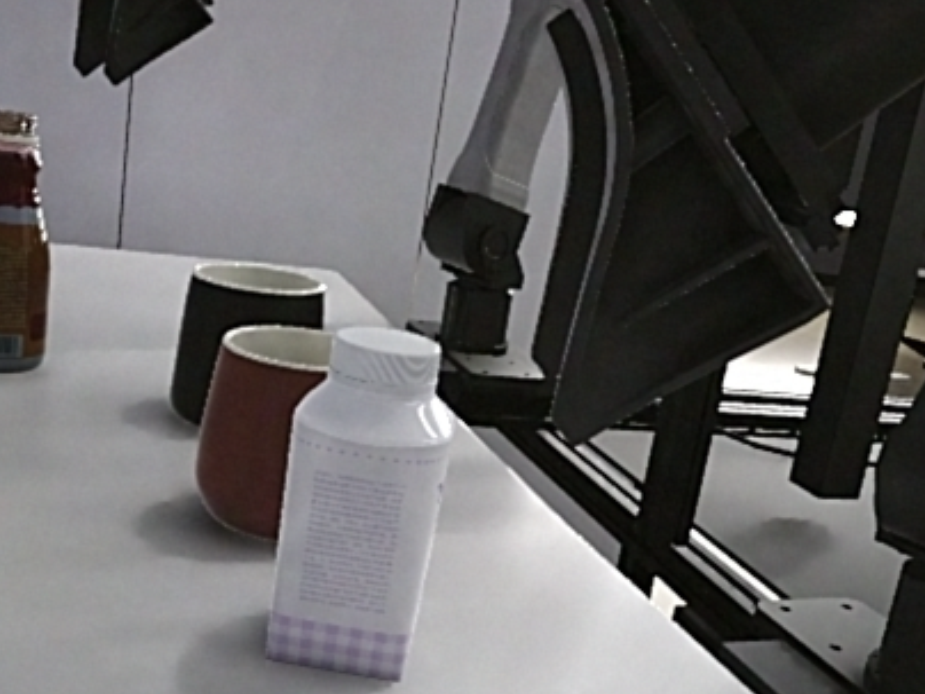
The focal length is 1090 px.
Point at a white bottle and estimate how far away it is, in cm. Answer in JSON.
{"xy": [333, 576], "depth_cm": 40.5}
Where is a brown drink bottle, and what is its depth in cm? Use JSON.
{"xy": [1, 310], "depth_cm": 69.0}
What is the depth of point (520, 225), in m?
0.974
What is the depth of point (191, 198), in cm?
124.9
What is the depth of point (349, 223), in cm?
134.3
